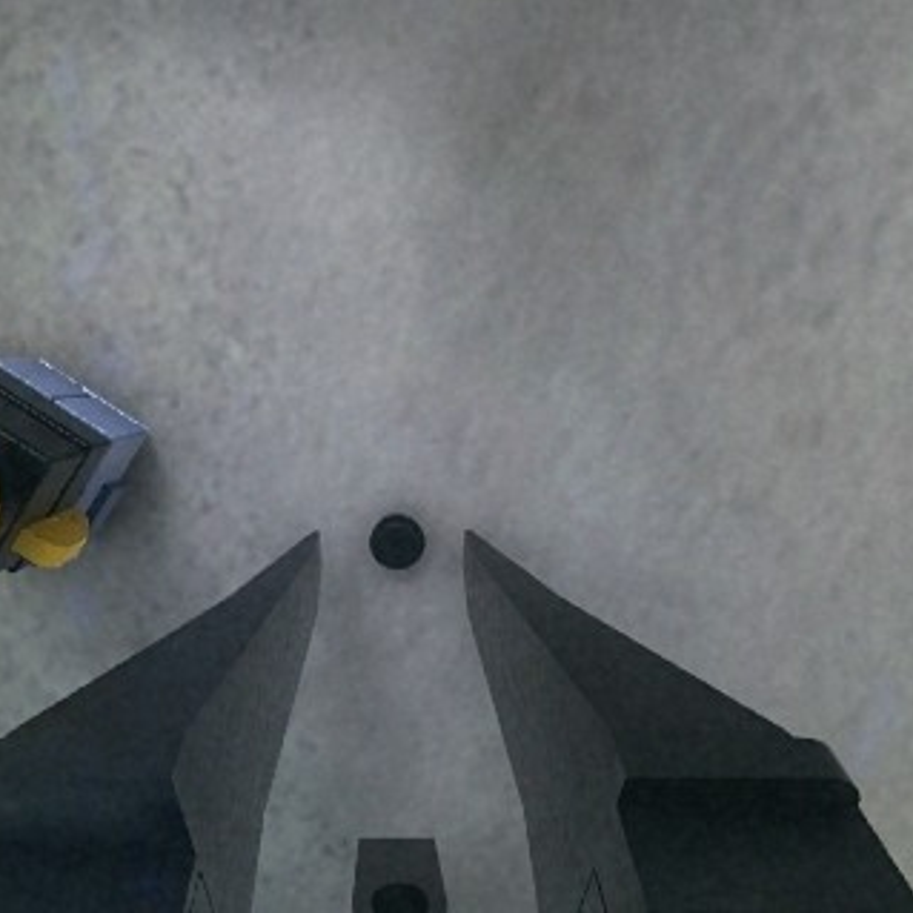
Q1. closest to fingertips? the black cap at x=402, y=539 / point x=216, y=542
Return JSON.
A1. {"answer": "black cap at x=402, y=539"}

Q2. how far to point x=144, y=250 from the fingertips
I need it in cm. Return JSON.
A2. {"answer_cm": 9.7}

